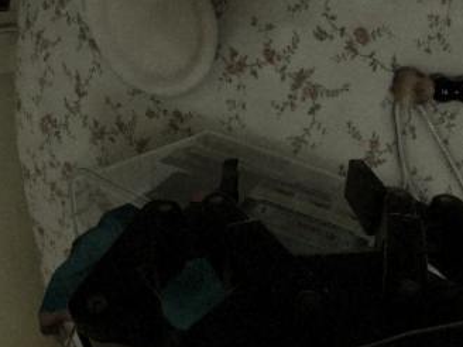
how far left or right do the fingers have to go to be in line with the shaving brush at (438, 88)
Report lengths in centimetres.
Right: 23.8 cm
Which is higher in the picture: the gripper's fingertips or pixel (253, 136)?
Pixel (253, 136)
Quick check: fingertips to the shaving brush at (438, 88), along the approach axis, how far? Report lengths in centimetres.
23.8 cm
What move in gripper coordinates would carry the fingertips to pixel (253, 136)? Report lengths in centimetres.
Left: 0.1 cm, down: 10.8 cm and forward: 36.9 cm
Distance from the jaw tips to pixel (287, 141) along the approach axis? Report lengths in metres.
0.347 m
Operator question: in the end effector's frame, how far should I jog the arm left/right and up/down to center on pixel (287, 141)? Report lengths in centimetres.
Right: 5.1 cm and down: 11.0 cm
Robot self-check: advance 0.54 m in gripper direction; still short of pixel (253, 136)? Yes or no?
No
